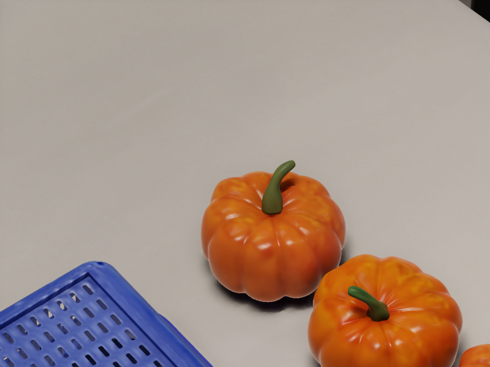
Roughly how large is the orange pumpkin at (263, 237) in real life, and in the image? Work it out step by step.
Actual size ≈ 8.3 cm
Edge pixels: (204, 255), (343, 215)
Size in the image = √((343 - 204)² + (255 - 215)²) = 145 px
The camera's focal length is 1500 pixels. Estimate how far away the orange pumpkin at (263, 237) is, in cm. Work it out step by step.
Distance = focal length · actual size / size in the image = 1500 · 8.3 / 145 = 85.9 cm
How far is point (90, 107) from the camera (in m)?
0.95
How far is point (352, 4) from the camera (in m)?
1.02
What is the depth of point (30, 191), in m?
0.91
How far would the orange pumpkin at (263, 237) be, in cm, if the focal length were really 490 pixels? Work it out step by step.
Distance = focal length · actual size / size in the image = 490 · 8.3 / 145 = 28.0 cm
